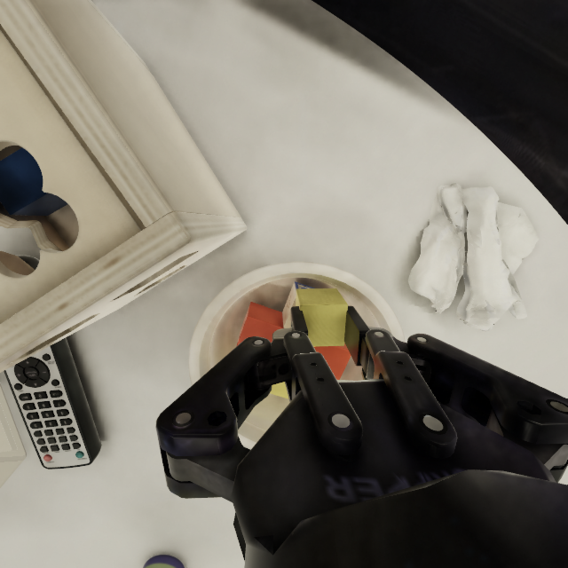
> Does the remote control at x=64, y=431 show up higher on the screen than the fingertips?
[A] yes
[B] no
B
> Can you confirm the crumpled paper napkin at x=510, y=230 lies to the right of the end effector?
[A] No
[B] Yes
B
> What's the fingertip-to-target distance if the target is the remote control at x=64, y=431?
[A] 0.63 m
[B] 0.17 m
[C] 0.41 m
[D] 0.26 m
D
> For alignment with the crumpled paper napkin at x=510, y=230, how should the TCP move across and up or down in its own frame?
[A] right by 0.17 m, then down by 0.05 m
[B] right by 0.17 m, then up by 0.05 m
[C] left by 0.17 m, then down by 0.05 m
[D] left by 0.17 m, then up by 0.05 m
B
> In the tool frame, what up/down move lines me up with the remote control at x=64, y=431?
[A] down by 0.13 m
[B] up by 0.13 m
A
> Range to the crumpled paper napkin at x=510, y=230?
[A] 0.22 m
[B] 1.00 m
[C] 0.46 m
A
